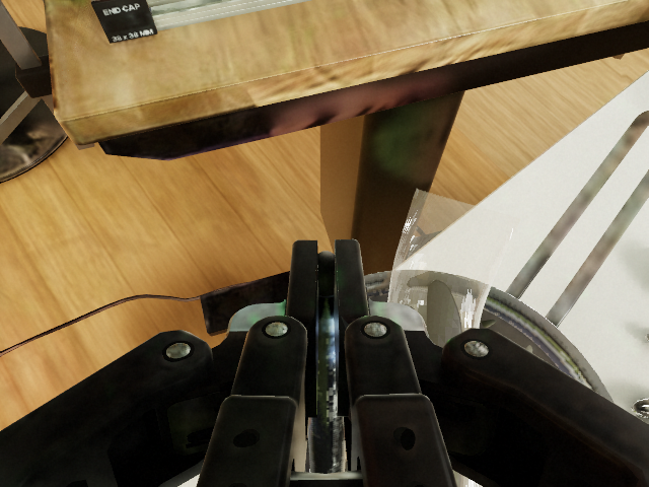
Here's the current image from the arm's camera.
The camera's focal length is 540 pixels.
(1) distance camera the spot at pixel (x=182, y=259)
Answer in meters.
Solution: approx. 1.144 meters
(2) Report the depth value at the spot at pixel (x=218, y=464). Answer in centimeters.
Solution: approx. 7.4 centimeters
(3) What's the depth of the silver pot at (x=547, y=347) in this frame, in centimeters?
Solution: approx. 24.5 centimeters
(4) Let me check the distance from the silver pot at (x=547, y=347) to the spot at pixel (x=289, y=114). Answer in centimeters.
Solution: approx. 31.1 centimeters
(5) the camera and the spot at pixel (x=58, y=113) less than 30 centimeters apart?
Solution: no
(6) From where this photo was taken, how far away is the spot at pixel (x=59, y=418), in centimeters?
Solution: approx. 8.7 centimeters
